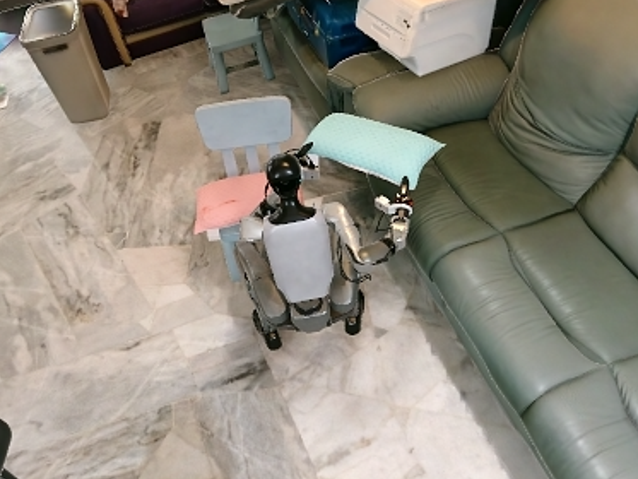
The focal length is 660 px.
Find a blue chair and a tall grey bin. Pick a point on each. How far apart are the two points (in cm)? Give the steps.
Blue chair: at (248, 117), depth ≈ 254.6 cm
Tall grey bin: at (70, 76), depth ≈ 340.9 cm
Gap across the image ≈ 104.8 cm
Depth gap = 340.9 - 254.6 = 86.3 cm
Distance = sqrt(gap across the image^2 + depth gap^2) = sqrt(104.8^2 + 86.3^2) = 135.8 cm
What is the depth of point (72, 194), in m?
3.27
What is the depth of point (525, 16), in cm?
245.5
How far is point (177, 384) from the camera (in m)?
2.47
